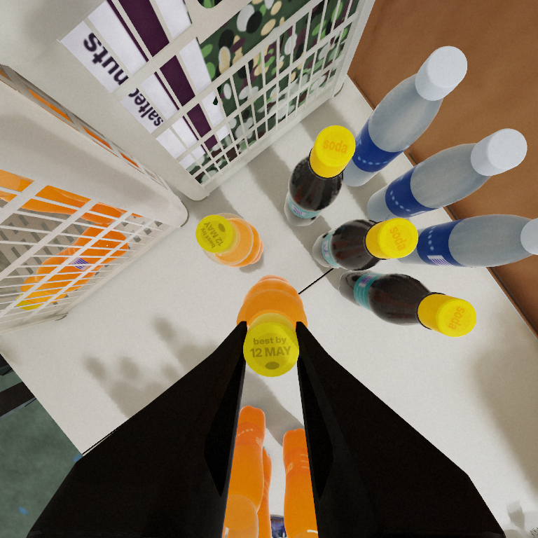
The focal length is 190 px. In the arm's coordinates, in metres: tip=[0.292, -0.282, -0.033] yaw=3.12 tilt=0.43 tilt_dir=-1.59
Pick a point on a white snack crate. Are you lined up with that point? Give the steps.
White snack crate: at (36, 33)
Spot straight below the gripper: (272, 311)
Gap right in the picture ≈ -0.105 m
Gap up in the picture ≈ 0.141 m
Picture right, in the arm's axes = (cos(yaw), sin(yaw)) = (cos(3.12), sin(3.12)) = (-1.000, 0.022)
Picture up, in the arm's axes = (-sin(yaw), cos(yaw)) = (-0.022, -1.000)
Move = gap right × picture right + gap up × picture up = -0.105 × (-1.000, 0.022) + 0.141 × (-0.022, -1.000) = (0.102, -0.143) m
New position = tip + move = (0.292, -0.282) + (0.102, -0.143) = (0.394, -0.425) m
Distance to move = √(0.102² + (-0.143)²) = 0.176 m
Lined up (within 0.02 m)? 0.176 ≥ 0.02, so no
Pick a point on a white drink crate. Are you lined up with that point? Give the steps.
White drink crate: at (67, 160)
Spot straight below the gripper: (272, 311)
Gap right in the picture ≈ -0.140 m
Gap up in the picture ≈ 0.108 m
Picture right, in the arm's axes = (cos(yaw), sin(yaw)) = (cos(3.12), sin(3.12)) = (-1.000, 0.022)
Picture up, in the arm's axes = (-sin(yaw), cos(yaw)) = (-0.022, -1.000)
Move = gap right × picture right + gap up × picture up = -0.140 × (-1.000, 0.022) + 0.108 × (-0.022, -1.000) = (0.138, -0.111) m
New position = tip + move = (0.292, -0.282) + (0.138, -0.111) = (0.430, -0.393) m
Distance to move = √(0.138² + (-0.111)²) = 0.177 m
Lined up (within 0.02 m)? 0.177 ≥ 0.02, so no
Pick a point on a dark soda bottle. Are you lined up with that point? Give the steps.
Dark soda bottle: at (357, 288)
Spot straight below the gripper: (272, 311)
Gap right in the picture ≈ 0.104 m
Gap up in the picture ≈ 0.003 m
Picture right, in the arm's axes = (cos(yaw), sin(yaw)) = (cos(3.12), sin(3.12)) = (-1.000, 0.022)
Picture up, in the arm's axes = (-sin(yaw), cos(yaw)) = (-0.022, -1.000)
Move = gap right × picture right + gap up × picture up = 0.104 × (-1.000, 0.022) + 0.003 × (-0.022, -1.000) = (-0.104, -0.001) m
New position = tip + move = (0.292, -0.282) + (-0.104, -0.001) = (0.188, -0.283) m
Distance to move = √((-0.104)² + (-0.001)²) = 0.104 m
Lined up (within 0.02 m)? 0.104 ≥ 0.02, so no
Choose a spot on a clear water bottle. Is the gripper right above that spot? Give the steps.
Clear water bottle: at (443, 177)
Spot straight below the gripper: (272, 311)
Gap right in the picture ≈ 0.154 m
Gap up in the picture ≈ 0.112 m
Picture right, in the arm's axes = (cos(yaw), sin(yaw)) = (cos(3.12), sin(3.12)) = (-1.000, 0.022)
Picture up, in the arm's axes = (-sin(yaw), cos(yaw)) = (-0.022, -1.000)
Move = gap right × picture right + gap up × picture up = 0.154 × (-1.000, 0.022) + 0.112 × (-0.022, -1.000) = (-0.156, -0.109) m
New position = tip + move = (0.292, -0.282) + (-0.156, -0.109) = (0.136, -0.391) m
Distance to move = √((-0.156)² + (-0.109)²) = 0.190 m
Lined up (within 0.02 m)? 0.190 ≥ 0.02, so no
